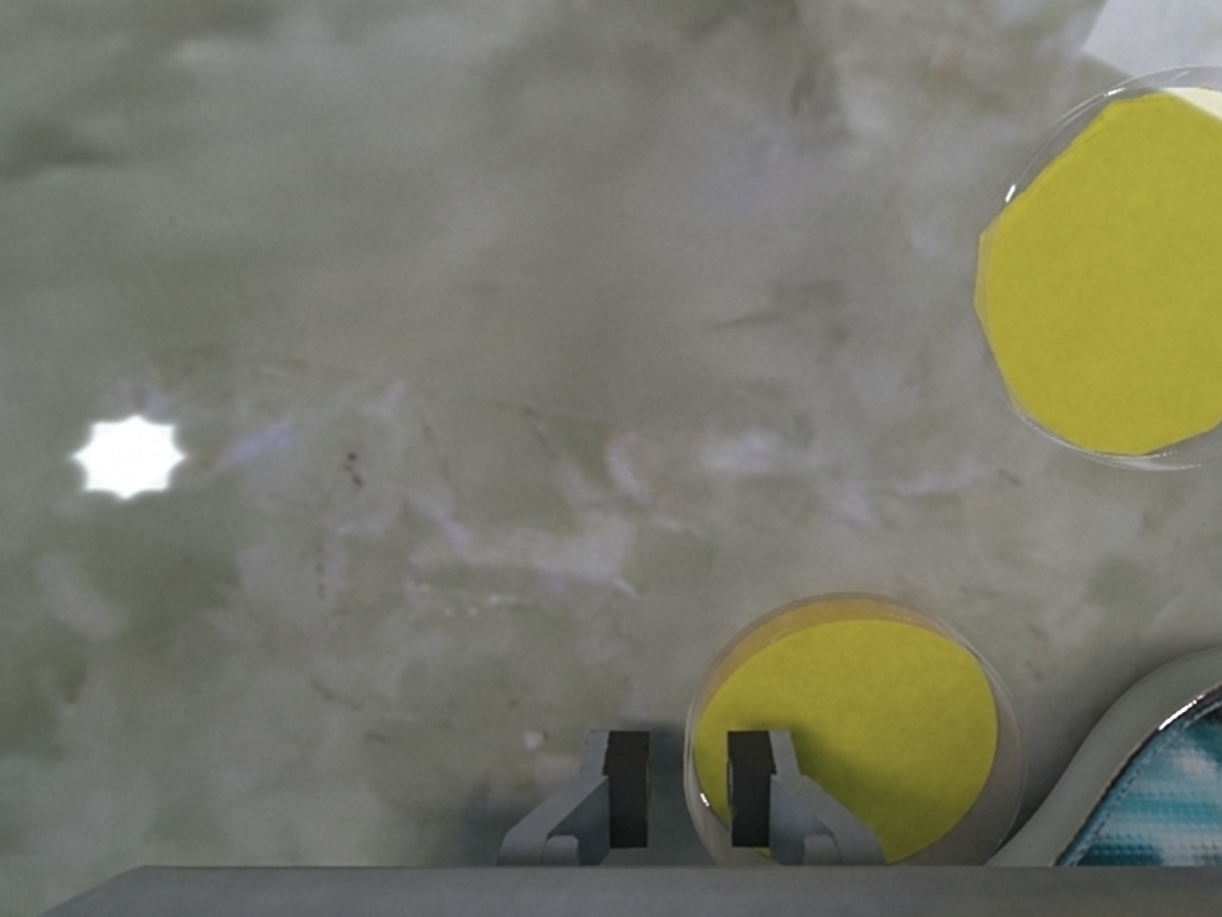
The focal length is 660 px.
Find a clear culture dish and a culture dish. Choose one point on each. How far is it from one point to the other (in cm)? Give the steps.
Clear culture dish: at (992, 817), depth ~ 16.9 cm
Culture dish: at (1148, 321), depth ~ 15.5 cm
Gap across the image ~ 12.9 cm
Depth gap = 16.9 - 15.5 = 1.4 cm
Straight-line distance = sqrt(gap across the image**2 + depth gap**2) = sqrt(12.9**2 + 1.4**2) = 13.0 cm
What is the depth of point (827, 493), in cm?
16.5
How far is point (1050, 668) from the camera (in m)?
0.174
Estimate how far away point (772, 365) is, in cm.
15.9
